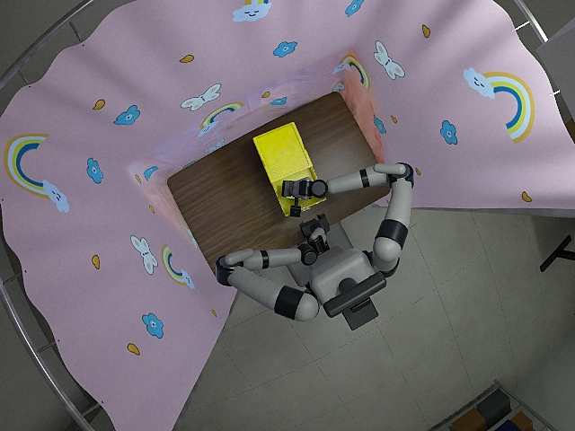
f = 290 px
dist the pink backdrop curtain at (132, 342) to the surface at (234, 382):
2.0 metres
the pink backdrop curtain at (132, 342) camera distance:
0.6 metres
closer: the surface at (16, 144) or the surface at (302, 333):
the surface at (16, 144)
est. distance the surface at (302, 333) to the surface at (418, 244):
1.2 metres
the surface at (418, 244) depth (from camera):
2.2 metres
